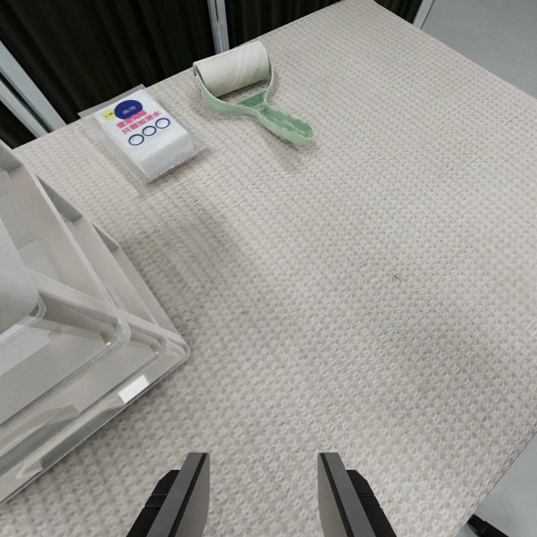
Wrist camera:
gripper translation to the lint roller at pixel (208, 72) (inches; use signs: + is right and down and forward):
(-3.0, -13.8, 9.3)
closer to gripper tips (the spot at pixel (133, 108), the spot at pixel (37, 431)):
spot at pixel (37, 431)
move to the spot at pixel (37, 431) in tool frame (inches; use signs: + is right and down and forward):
(-5.9, 1.0, 3.4)
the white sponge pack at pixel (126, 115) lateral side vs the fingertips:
left
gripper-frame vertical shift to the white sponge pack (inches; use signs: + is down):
-11.0
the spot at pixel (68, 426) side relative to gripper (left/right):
left
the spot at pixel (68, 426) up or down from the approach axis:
down
